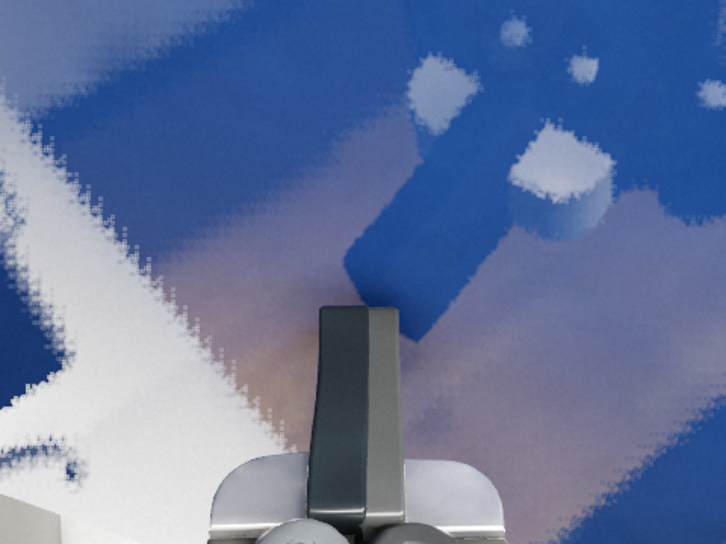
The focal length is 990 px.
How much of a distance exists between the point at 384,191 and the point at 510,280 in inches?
0.81

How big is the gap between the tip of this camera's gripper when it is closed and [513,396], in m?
0.025

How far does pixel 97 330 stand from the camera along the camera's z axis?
189 millimetres

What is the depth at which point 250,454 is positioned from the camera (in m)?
0.214

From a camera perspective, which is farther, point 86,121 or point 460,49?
point 86,121

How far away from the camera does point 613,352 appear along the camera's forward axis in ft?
0.435

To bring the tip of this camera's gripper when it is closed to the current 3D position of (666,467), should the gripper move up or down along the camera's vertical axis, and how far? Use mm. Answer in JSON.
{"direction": "down", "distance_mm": 19}

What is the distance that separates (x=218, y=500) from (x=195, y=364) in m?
0.070

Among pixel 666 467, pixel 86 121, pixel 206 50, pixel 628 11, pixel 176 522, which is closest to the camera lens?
pixel 628 11

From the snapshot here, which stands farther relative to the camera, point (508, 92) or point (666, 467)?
point (666, 467)

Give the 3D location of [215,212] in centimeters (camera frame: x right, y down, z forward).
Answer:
(-2.1, -0.8, 14.0)

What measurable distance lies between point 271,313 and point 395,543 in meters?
0.059

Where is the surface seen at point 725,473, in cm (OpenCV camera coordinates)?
(5.5, 3.0, 14.8)

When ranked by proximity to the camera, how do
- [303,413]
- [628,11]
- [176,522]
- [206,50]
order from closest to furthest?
[628,11] < [206,50] < [303,413] < [176,522]

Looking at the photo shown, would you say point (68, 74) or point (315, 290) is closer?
point (68, 74)

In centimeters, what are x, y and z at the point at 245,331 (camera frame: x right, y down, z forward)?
(-2.0, 1.0, 16.7)

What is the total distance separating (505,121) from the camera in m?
0.105

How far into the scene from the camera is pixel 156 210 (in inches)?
5.72

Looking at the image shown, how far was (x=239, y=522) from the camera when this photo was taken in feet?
0.378

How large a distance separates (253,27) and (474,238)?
0.038 m

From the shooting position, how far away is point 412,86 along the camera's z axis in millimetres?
106

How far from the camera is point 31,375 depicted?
22.3 cm

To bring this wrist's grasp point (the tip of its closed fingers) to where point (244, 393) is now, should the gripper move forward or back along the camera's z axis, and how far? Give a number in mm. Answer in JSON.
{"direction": "forward", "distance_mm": 40}

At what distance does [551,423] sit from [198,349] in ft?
0.214

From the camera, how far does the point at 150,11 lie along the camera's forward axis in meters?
0.111

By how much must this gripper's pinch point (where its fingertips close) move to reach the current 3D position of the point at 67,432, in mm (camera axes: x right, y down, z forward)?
(-74, 28, 99)

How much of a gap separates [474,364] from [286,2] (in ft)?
0.221
